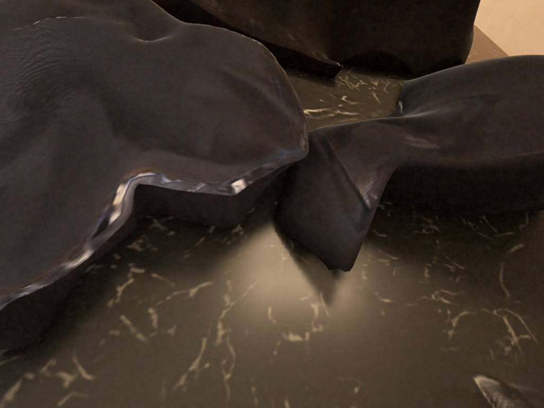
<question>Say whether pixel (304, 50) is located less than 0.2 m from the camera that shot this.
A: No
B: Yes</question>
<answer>A</answer>
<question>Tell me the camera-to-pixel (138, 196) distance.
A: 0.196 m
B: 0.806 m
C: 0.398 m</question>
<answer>A</answer>
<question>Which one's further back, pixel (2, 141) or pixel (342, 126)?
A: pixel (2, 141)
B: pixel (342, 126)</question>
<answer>B</answer>
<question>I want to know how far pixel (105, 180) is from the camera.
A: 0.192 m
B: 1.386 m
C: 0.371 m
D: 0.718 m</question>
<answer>A</answer>
